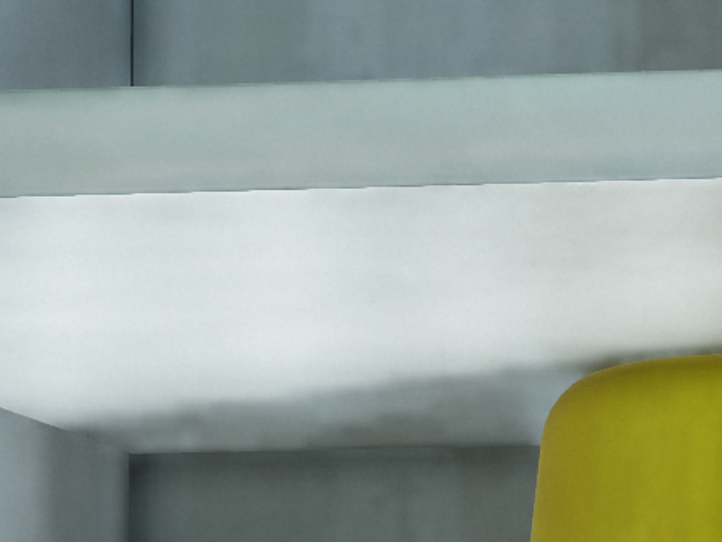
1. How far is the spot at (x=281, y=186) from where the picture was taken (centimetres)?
17.5
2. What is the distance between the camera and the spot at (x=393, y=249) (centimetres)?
20.3
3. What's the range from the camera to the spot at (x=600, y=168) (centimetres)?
17.2
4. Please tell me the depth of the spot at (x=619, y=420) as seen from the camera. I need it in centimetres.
28.1
